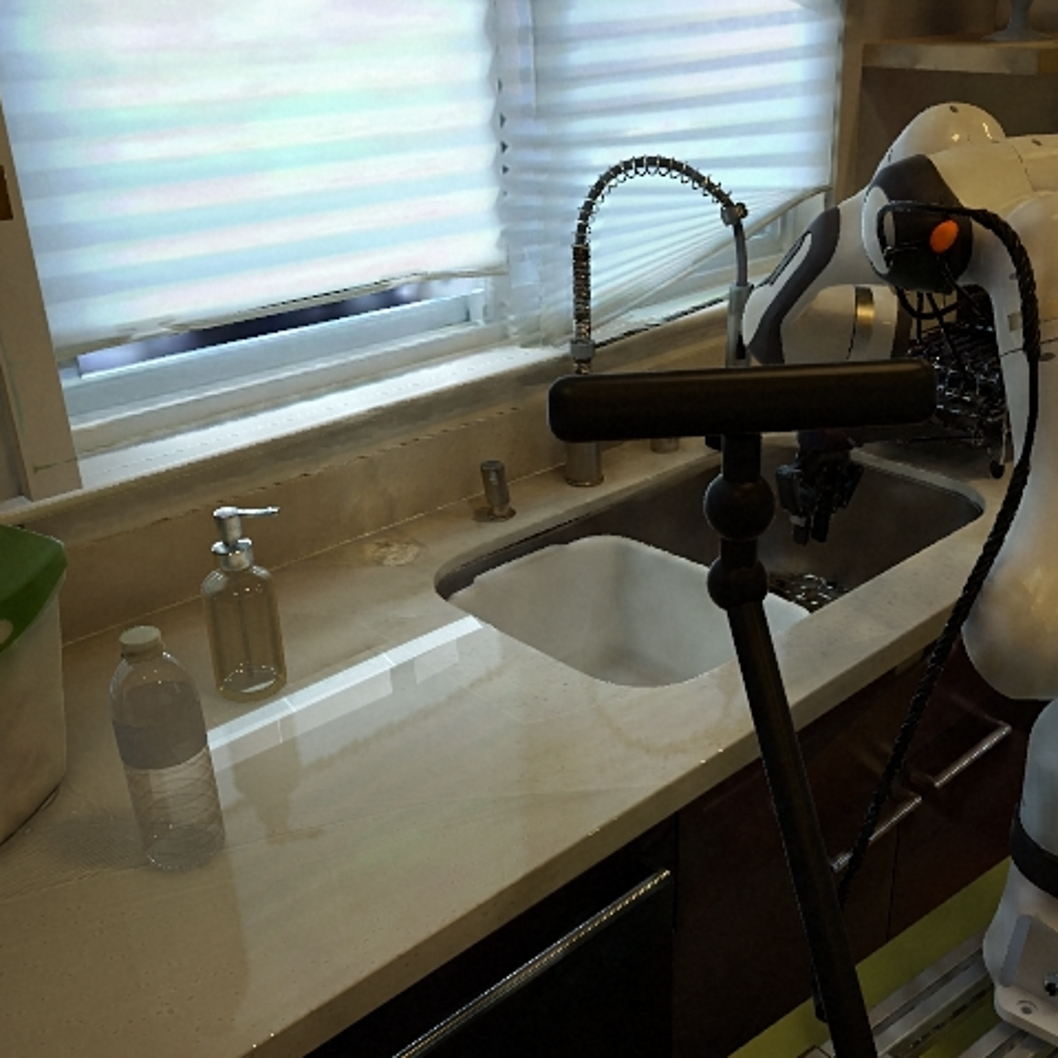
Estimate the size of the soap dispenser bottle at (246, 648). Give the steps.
True span ≈ 13.2 cm
Edge pixels: (235, 571), (254, 700)
Span in pixels = √((254 − 235)² + (700 − 571)²) = 130 px
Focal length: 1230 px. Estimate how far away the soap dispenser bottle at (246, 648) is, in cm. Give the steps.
Depth = focal length × true span ÷ span in pixels = 1230 × 13.2 ÷ 130 = 124.9 cm
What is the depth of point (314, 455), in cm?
146.4
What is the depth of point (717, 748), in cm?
111.9
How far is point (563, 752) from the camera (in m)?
1.116
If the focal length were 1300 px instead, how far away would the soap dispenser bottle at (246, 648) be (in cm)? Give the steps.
Depth = focal length × true span ÷ span in pixels = 1300 × 13.2 ÷ 130 = 132.0 cm
